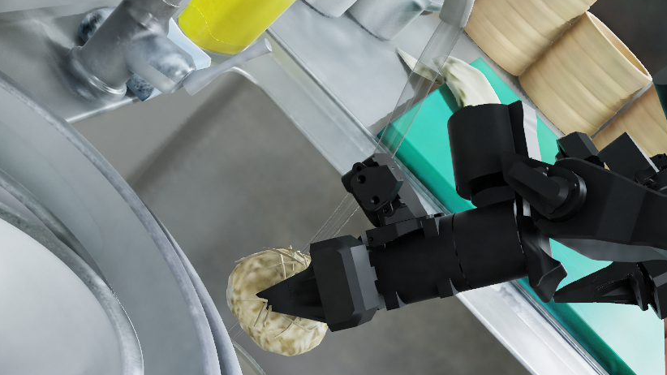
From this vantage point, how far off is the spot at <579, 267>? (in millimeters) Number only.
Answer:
1265
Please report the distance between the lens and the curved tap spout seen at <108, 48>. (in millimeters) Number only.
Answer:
796
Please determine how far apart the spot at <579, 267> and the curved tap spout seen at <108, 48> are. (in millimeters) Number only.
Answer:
656
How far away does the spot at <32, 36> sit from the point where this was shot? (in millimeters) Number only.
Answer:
799
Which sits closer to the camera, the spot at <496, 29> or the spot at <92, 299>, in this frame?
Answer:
spot at <92, 299>
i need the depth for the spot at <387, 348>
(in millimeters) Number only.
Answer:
1079
